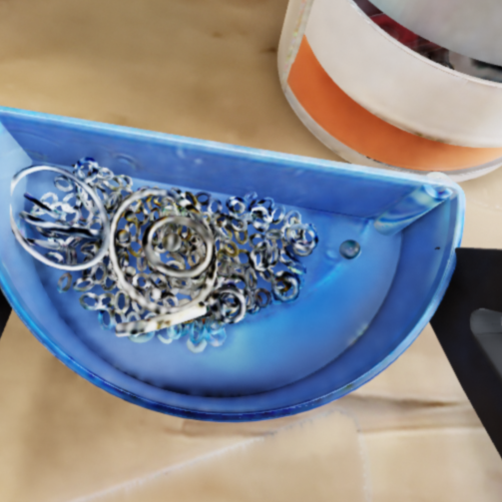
sideways offset of the silver round jewellery at (75, 232) from fingertips: 3 centimeters to the left
the silver round jewellery at (75, 232) distance along gripper axis: 1 centimeter
